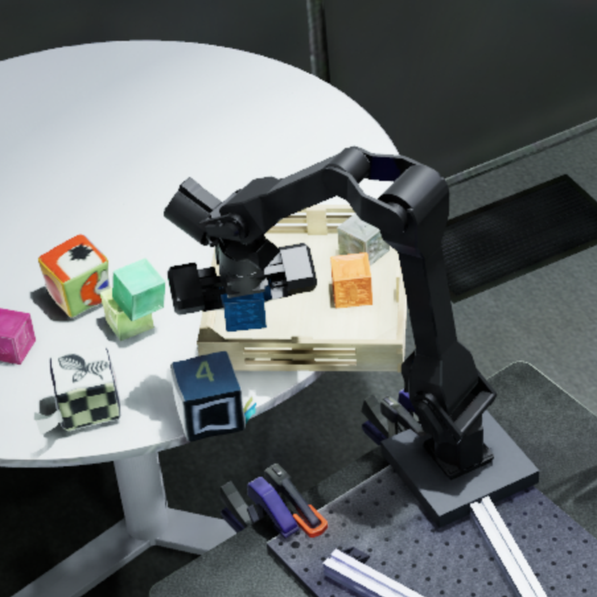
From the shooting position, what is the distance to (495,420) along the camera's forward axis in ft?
6.749

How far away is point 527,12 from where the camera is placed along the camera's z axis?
11.518ft

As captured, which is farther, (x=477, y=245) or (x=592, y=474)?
(x=477, y=245)

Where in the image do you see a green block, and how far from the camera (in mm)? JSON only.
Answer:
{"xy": [147, 292], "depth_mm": 2232}

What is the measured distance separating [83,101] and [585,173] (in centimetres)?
140.3

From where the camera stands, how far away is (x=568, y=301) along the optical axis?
11.116 feet

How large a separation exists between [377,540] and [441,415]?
174 millimetres

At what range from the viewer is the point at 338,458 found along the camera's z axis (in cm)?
310.2

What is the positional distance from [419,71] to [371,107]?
128 mm

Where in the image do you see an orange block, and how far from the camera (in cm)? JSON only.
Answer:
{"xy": [355, 272], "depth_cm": 228.6}

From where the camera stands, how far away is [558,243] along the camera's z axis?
138.89 inches

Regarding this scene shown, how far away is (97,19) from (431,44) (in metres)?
0.775

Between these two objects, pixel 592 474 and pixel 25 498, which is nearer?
pixel 592 474

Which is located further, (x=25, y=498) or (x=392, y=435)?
(x=25, y=498)

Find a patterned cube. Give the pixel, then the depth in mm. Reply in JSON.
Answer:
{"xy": [196, 398], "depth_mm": 2086}

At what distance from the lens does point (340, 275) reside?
7.501ft

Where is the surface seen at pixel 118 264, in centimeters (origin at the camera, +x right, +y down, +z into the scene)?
(-27.1, -5.1, 242.2)

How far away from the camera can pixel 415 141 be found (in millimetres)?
3574

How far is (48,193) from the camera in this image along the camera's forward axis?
256.5cm

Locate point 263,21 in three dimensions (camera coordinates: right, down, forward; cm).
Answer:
(-6.9, -54.7, 319.5)
